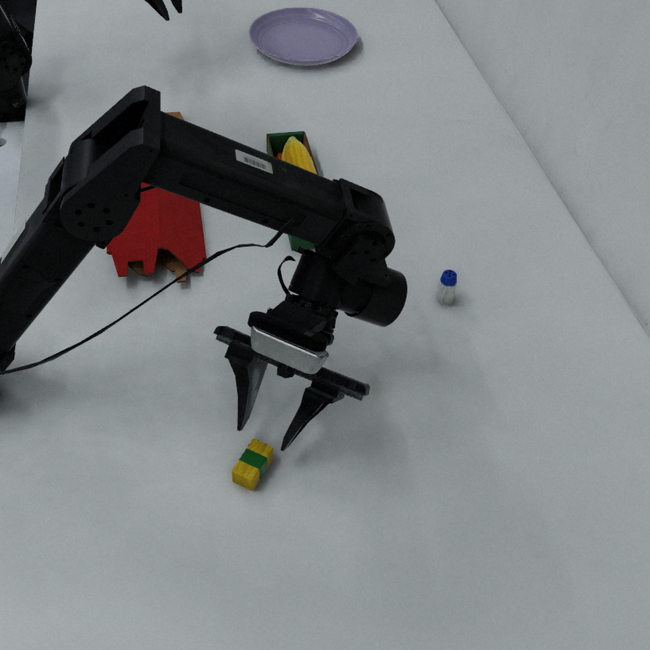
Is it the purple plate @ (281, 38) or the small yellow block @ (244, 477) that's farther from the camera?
the purple plate
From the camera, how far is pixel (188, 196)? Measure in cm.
approximately 68.1cm
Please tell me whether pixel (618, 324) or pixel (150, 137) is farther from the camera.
pixel (618, 324)
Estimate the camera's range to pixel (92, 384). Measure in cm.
approximately 90.1cm
